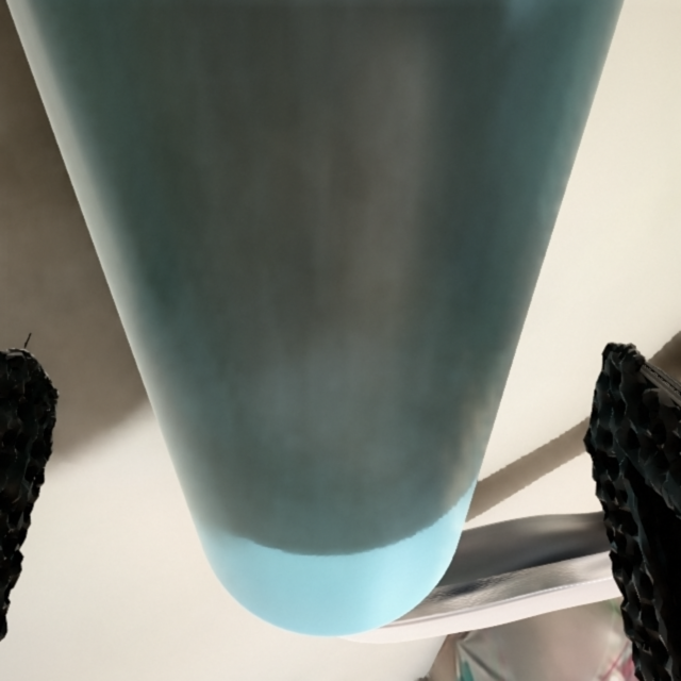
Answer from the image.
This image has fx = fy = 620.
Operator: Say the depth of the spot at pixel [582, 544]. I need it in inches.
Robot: 10.4 inches from the camera.
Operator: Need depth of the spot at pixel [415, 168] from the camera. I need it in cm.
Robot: 5.6 centimetres, roughly.
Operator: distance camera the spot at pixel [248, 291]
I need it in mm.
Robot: 67 millimetres, roughly.
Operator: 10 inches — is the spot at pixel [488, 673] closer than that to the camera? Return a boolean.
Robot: false
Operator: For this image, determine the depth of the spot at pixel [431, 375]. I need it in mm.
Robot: 83 millimetres.
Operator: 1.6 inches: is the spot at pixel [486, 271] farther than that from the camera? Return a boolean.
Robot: true
